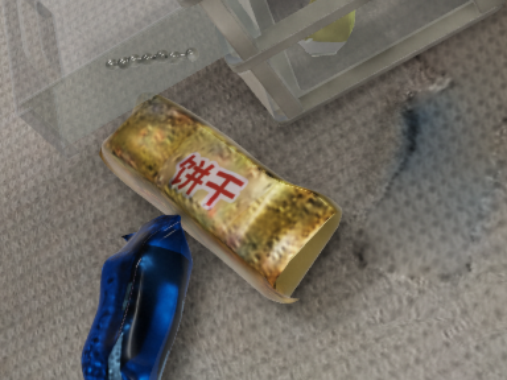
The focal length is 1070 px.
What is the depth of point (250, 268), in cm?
58.3
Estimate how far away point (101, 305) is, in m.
0.628
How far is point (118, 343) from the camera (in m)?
0.608
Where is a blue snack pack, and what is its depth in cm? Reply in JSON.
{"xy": [147, 272], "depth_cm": 62.2}
